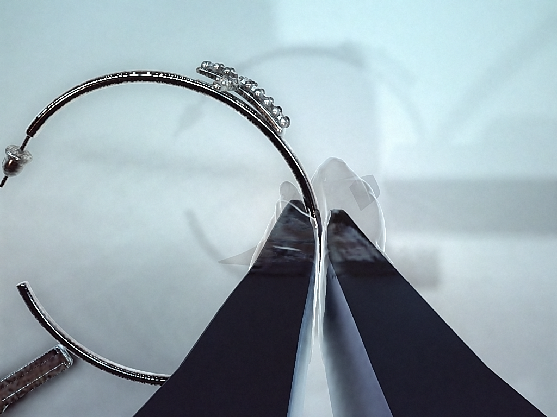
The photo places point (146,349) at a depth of 5 inches.
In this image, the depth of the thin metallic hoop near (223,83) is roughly 3 inches.
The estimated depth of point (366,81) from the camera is 5 inches.
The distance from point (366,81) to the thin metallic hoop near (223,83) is 2 inches.
